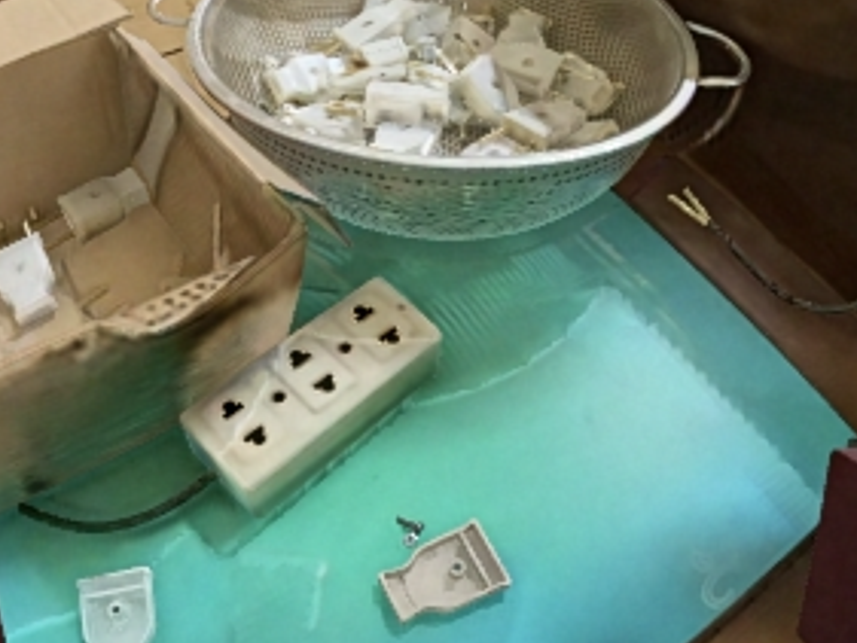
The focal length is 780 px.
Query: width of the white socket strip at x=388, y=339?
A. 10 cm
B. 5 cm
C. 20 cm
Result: B
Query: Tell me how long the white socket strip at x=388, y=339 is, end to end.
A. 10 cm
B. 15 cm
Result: A
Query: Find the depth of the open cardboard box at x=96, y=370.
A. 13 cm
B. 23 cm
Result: B
